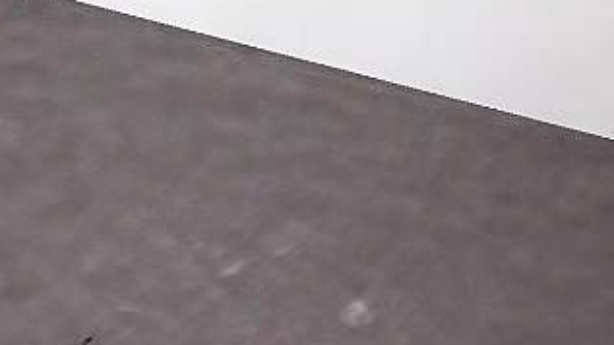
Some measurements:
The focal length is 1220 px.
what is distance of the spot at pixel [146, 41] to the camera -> ~732 mm.
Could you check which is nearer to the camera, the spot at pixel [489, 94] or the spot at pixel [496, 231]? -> The spot at pixel [496, 231].
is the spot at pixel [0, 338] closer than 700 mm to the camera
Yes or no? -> Yes.
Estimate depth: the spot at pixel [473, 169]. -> ~627 mm.
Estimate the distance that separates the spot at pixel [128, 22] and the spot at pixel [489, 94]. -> ~226 mm.
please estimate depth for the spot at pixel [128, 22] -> ~752 mm.
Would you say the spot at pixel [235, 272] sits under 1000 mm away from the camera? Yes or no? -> Yes.
